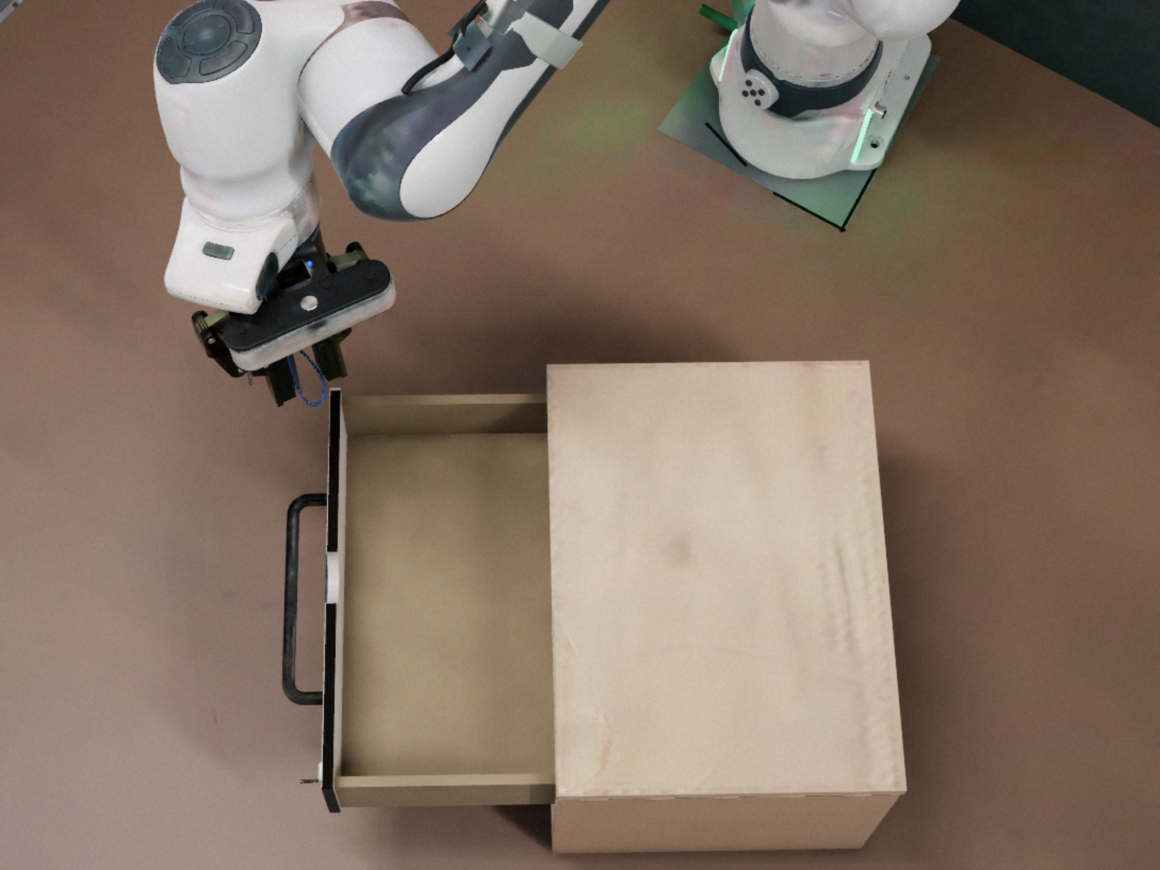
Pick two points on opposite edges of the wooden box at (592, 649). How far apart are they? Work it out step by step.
Real size ≈ 38.6 cm
Endpoints: (588, 364), (596, 852)
Size in pixels = √((596 − 588)² + (852 − 364)²) = 488 px
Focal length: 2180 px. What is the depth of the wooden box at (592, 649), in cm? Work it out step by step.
Depth = focal length × real size ÷ size in pixels = 2180 × 38.6 ÷ 488 = 172.4 cm
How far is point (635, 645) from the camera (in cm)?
162.8
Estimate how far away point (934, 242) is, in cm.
200.3
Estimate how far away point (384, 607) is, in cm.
173.0
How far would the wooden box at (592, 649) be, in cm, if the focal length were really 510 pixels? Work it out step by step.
Depth = focal length × real size ÷ size in pixels = 510 × 38.6 ÷ 488 = 40.3 cm
